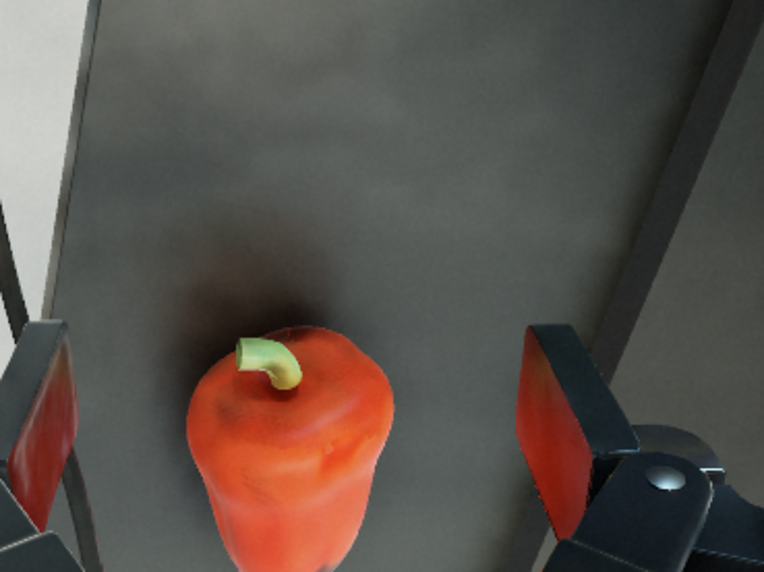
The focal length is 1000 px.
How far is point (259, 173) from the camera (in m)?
0.245
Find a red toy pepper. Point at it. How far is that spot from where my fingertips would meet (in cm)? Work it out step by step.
Where the fingertips would meet: pixel (298, 353), depth: about 17.8 cm
Red toy pepper: pixel (307, 498), depth: about 23.4 cm
Forward = object depth - fingertip depth = 23.4 - 17.8 = 5.6 cm
Right of the fingertips: about 0.3 cm
Down from the fingertips: about 4.0 cm
Straight-line distance = sqrt(forward^2 + right^2 + down^2) = sqrt(5.6^2 + 0.3^2 + 4.0^2) = 6.9 cm
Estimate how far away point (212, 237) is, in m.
0.250
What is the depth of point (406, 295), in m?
0.276
